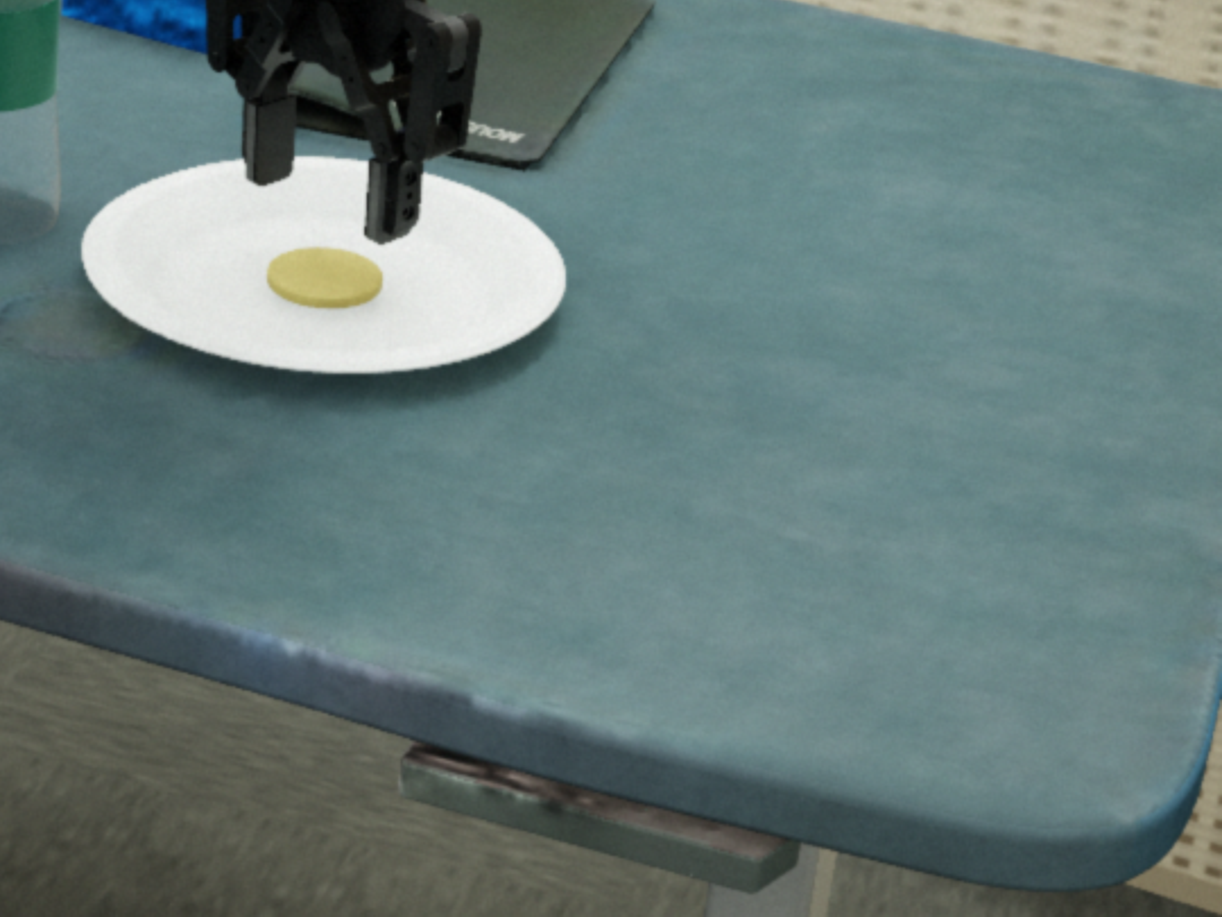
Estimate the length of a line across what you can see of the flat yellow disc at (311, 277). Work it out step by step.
Actual span ≈ 4.9 cm
Edge pixels: (267, 277), (382, 277)
Span in the image = 382 − 267 = 115 px
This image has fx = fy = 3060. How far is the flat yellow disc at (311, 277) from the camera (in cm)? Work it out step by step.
Distance = focal length × actual span ÷ span in the image = 3060 × 4.9 ÷ 115 = 130.4 cm
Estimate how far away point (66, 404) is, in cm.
118.8
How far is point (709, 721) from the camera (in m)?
1.031
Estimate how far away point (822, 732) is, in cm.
103.1
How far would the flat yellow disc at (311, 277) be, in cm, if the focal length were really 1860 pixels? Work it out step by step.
Distance = focal length × actual span ÷ span in the image = 1860 × 4.9 ÷ 115 = 79.3 cm
